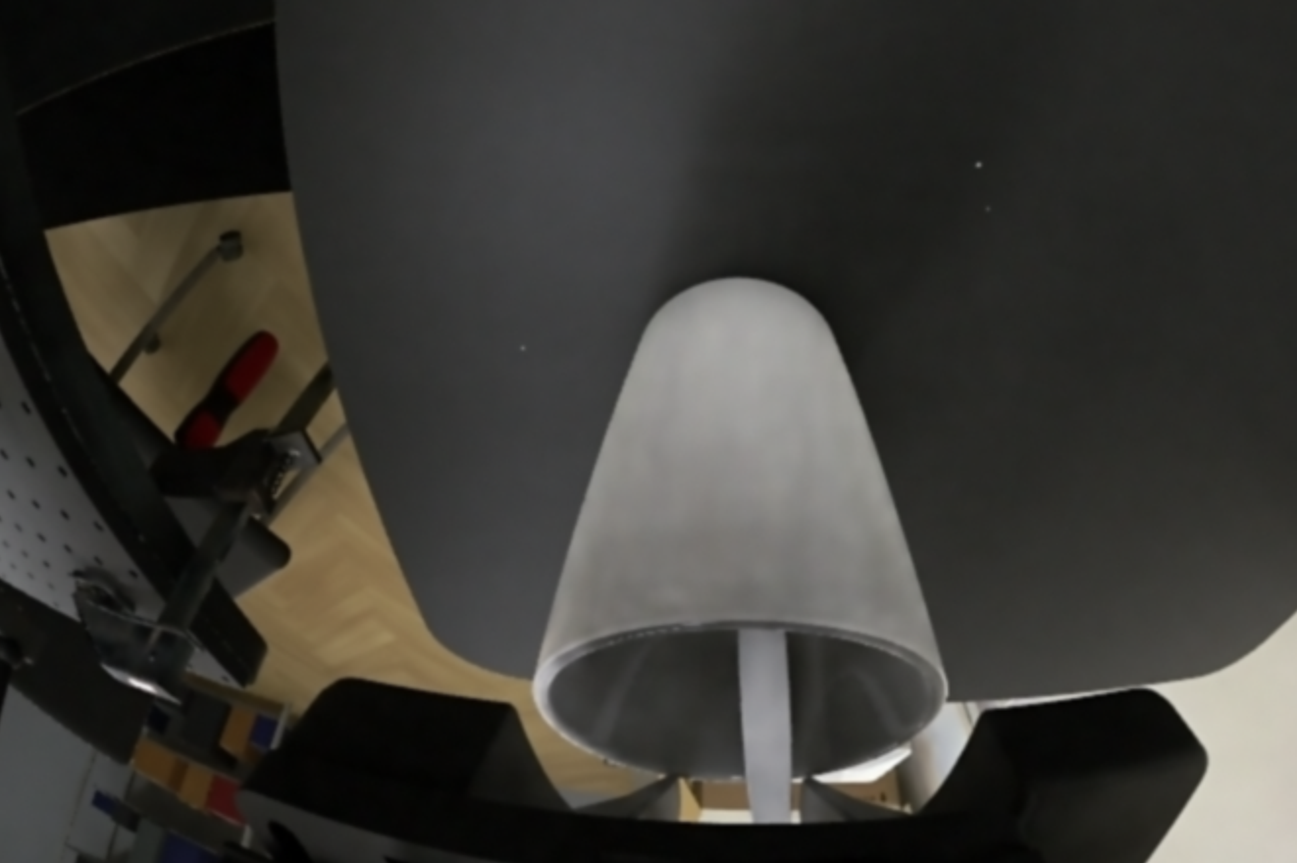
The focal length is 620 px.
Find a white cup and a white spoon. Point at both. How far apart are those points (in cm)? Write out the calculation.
White cup: at (697, 452), depth ~ 12.0 cm
White spoon: at (768, 716), depth ~ 14.8 cm
Offset in the image plane ~ 7.1 cm
Depth offset = 14.8 - 12.0 = 2.8 cm
Total distance = sqrt(offset in the image plane**2 + depth offset**2) = sqrt(7.1**2 + 2.8**2) = 7.6 cm
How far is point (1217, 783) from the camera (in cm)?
69.4
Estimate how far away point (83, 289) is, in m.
0.882
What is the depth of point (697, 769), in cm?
14.3
